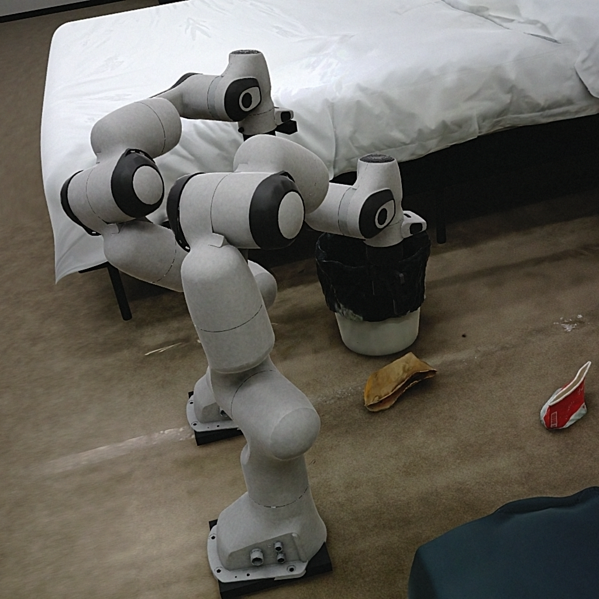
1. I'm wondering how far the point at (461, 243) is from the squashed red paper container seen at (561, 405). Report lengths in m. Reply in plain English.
Best guess: 0.84 meters.
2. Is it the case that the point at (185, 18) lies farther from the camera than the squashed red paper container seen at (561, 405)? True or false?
true
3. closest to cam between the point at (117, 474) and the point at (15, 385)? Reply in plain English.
I'd say the point at (117, 474).
